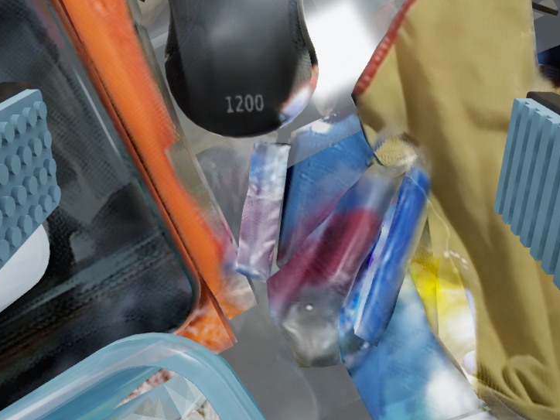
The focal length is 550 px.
<question>Report the depth value at the computer mouse seen at <220, 74>. Measure in mm.</question>
<answer>237 mm</answer>
<question>In terms of distance to the camera, which is greater: the clear plastic packet seen at <360, 210> or the point at <545, 199>?</question>
<answer>the clear plastic packet seen at <360, 210></answer>
<question>distance from camera to the point at <133, 11>, in mm?</question>
<answer>246 mm</answer>
<question>Give me the depth of the point at <149, 250>. Measure in mm.</question>
<answer>219 mm</answer>
<question>From where this photo was taken, how far away is the point at <425, 367>, in mm?</question>
<answer>247 mm</answer>
